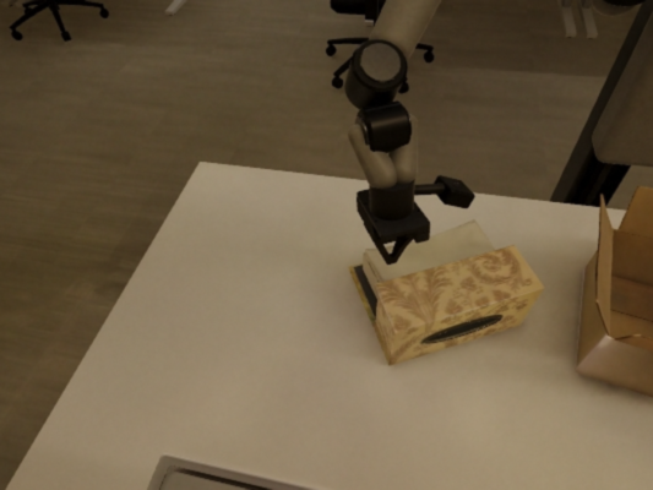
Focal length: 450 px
Taking 1000 mm as the threshold, is the point at (x=642, y=101) beyond it from the camera?
nope
From this vantage point, how far off is the grey cable cover seen at (x=175, y=461)? Tell me briefly.
635 mm.
If you stretched a string from the beige patterned tissue box seen at (x=409, y=326) straight to the grey cable cover seen at (x=175, y=461), how long would it be? Tell me briefly.
Estimated: 380 mm.
What's farther from the viewpoint: the point at (x=640, y=208) or the point at (x=412, y=169)? Tell me briefly.
The point at (x=640, y=208) is the more distant one.
